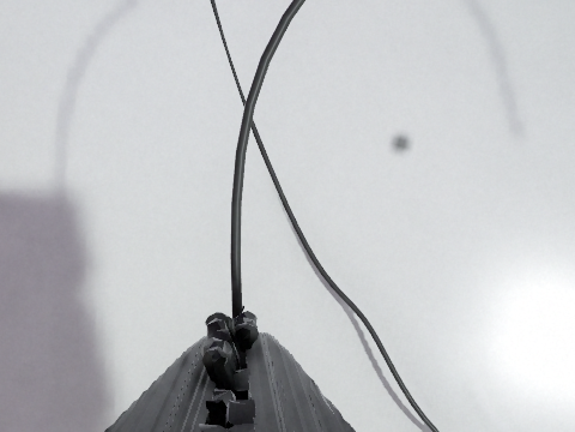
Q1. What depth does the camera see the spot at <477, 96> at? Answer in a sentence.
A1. The spot at <477, 96> has a depth from the camera of 167 millimeters.

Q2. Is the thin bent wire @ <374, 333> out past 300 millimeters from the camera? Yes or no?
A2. no

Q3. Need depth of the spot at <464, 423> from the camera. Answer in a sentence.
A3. Seen from the camera, the spot at <464, 423> lies at a depth of 166 millimeters.

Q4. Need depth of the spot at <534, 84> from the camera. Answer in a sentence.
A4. Measured from the camera, the spot at <534, 84> is 168 millimeters away.

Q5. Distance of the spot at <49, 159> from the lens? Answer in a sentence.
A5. In this image, the depth of the spot at <49, 159> is roughly 160 millimeters.

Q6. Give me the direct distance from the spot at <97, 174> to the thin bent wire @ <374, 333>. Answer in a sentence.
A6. Between the spot at <97, 174> and the thin bent wire @ <374, 333>, the distance is 69 millimeters.

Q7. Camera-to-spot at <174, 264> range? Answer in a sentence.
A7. Measured from the camera, the spot at <174, 264> is 162 millimeters away.

